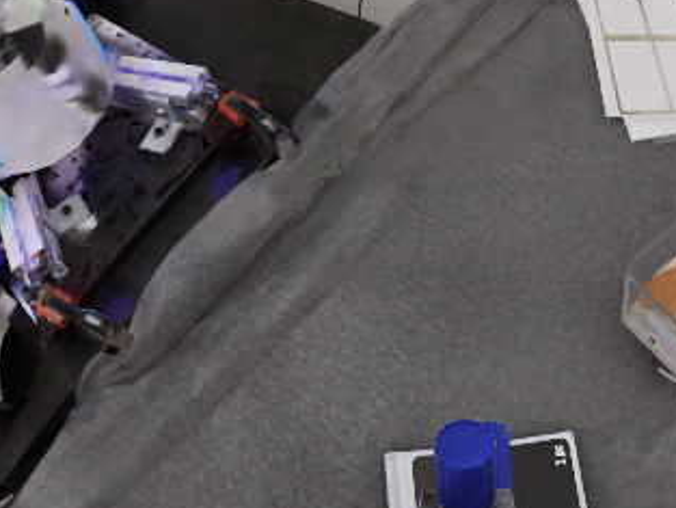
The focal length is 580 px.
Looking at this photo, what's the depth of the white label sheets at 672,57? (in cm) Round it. Around 48 cm.
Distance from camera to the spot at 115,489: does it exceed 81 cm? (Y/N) N
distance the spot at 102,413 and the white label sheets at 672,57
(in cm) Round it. My estimate is 61 cm.
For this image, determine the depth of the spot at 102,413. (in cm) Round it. Estimated at 44 cm.
